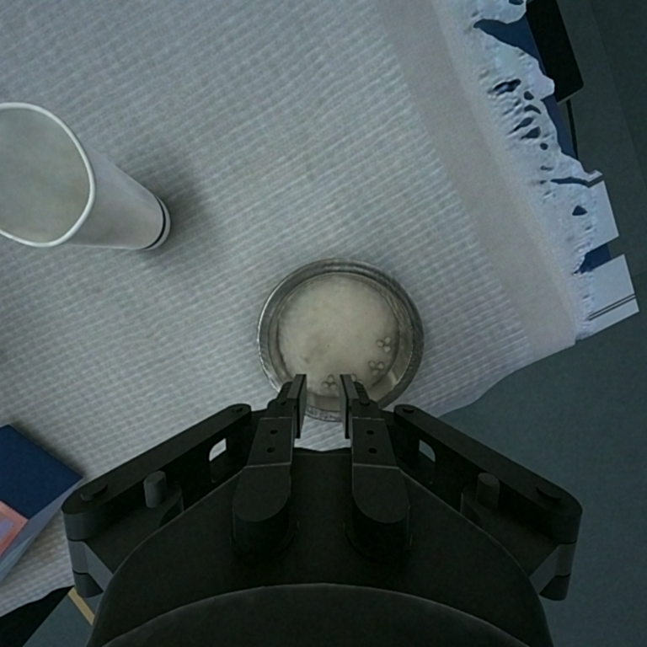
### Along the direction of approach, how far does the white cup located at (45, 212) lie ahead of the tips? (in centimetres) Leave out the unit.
3.5

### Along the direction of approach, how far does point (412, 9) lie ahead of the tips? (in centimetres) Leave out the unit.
8.5

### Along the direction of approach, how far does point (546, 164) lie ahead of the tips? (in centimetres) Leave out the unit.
8.4

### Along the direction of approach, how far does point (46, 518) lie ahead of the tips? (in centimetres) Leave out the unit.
7.3

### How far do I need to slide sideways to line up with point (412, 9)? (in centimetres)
right by 7.2

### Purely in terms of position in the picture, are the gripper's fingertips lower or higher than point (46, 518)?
higher

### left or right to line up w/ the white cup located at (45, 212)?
left

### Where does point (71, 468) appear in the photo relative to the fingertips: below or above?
below

